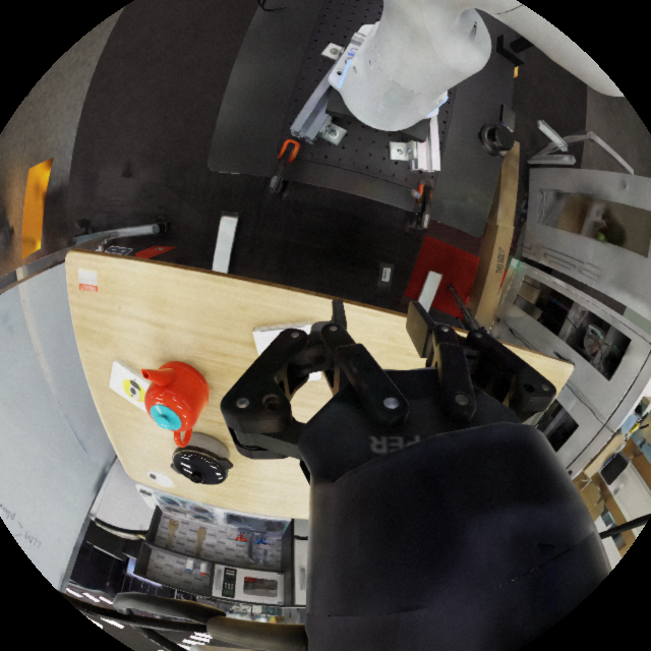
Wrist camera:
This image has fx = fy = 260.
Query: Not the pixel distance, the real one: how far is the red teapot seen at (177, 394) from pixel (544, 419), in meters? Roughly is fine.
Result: It comes to 1.75 meters.
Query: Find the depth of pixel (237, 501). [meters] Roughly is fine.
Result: It's about 0.63 meters away.
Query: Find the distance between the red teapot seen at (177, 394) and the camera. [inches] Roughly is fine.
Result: Looks like 13 inches.
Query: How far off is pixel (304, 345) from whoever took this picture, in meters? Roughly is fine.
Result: The depth is 0.12 meters.
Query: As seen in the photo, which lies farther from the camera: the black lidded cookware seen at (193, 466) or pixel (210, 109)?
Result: Pixel (210, 109) is the farther one.
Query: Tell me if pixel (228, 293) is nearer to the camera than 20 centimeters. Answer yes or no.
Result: No.
